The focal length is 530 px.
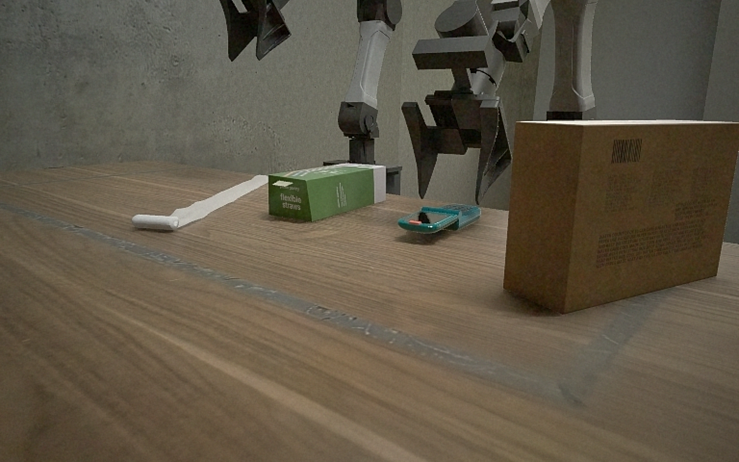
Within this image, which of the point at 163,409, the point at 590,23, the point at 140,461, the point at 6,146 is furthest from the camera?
the point at 6,146

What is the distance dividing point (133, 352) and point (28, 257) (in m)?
0.279

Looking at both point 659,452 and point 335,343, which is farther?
point 335,343

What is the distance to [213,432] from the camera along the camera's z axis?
251mm

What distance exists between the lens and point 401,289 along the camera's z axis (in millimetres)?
448

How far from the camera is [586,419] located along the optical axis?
0.871ft

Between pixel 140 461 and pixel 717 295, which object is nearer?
pixel 140 461

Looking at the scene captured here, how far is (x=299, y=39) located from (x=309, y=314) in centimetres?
153.2

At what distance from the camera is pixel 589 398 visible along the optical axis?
0.284 meters

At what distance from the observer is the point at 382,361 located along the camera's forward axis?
32.2 centimetres

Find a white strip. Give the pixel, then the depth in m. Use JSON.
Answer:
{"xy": [249, 186], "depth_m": 0.974}

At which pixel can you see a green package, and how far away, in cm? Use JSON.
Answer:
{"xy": [326, 197], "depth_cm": 71.1}

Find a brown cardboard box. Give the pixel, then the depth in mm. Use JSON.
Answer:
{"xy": [628, 190], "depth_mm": 400}

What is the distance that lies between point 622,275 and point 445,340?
0.553ft

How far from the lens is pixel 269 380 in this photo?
0.299 metres

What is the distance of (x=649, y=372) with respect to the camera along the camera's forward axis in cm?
31.3

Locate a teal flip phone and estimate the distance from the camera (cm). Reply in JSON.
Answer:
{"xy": [420, 219], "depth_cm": 60.8}

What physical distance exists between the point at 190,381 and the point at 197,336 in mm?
61

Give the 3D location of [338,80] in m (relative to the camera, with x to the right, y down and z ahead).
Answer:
(-0.114, -0.548, 1.920)

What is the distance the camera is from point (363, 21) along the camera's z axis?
1.245 meters

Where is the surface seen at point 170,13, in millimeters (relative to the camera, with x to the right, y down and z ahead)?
(-523, -571, 1390)
